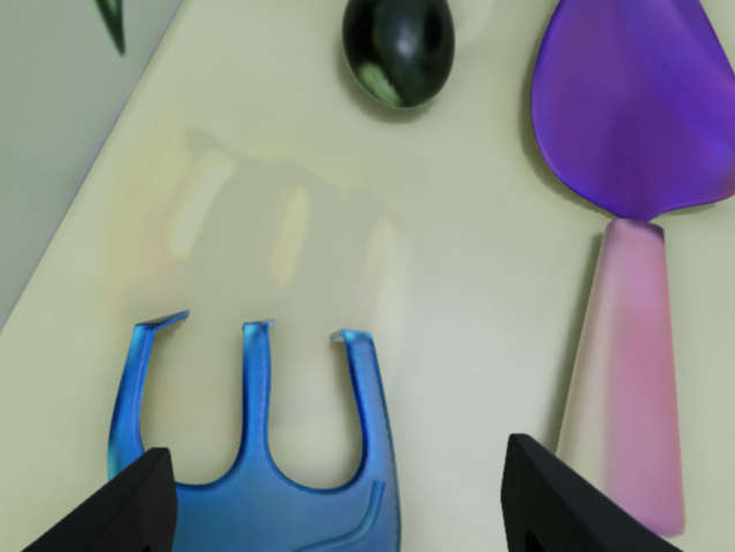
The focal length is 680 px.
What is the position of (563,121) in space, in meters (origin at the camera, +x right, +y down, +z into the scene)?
(0.067, -0.053, 0.234)

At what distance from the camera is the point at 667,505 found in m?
0.180

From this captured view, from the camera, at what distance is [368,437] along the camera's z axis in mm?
188

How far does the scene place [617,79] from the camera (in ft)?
0.805

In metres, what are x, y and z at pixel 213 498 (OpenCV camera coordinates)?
(-0.041, 0.059, 0.181)

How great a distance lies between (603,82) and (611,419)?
0.123 metres

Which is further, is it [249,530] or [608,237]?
[608,237]

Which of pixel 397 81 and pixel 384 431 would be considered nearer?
pixel 384 431

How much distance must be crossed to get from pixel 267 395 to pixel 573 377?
3.60 inches

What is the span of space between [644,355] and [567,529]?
12.9 centimetres

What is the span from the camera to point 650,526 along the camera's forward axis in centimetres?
17.8

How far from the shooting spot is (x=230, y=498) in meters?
0.181

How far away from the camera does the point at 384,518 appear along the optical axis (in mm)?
182

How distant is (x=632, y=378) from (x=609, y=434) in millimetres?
18

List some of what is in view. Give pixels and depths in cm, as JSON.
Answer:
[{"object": "trowel", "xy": [619, 67], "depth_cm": 24.7}]

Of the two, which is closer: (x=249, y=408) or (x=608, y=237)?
(x=249, y=408)

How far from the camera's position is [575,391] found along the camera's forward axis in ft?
0.655

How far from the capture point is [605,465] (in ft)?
0.602
